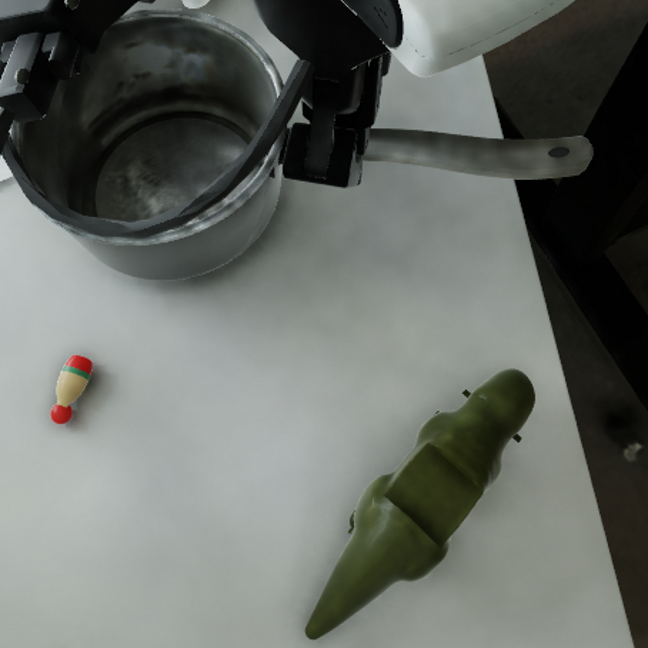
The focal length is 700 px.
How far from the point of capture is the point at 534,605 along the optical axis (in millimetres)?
374

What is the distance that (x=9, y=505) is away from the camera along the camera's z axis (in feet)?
1.288

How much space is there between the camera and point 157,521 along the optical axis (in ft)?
1.276

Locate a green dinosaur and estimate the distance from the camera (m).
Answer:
(393, 530), 0.330 m

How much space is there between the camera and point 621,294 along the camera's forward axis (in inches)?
42.86

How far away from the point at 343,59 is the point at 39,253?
273mm

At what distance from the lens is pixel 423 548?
1.078ft

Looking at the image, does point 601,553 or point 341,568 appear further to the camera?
point 601,553

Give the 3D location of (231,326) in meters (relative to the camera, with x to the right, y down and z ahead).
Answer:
(-0.055, 0.000, 0.421)

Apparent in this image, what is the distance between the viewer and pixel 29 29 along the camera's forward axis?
0.646 ft

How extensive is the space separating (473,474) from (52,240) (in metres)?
0.290

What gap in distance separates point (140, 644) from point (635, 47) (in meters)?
0.711

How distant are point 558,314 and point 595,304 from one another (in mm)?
118

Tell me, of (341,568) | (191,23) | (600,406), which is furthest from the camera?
(600,406)

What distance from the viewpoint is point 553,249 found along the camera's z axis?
43.88 inches

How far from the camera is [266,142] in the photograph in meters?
0.203

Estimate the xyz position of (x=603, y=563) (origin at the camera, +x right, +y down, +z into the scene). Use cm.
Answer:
(14.1, 12.0, 38.0)

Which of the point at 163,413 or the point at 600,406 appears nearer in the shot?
the point at 163,413
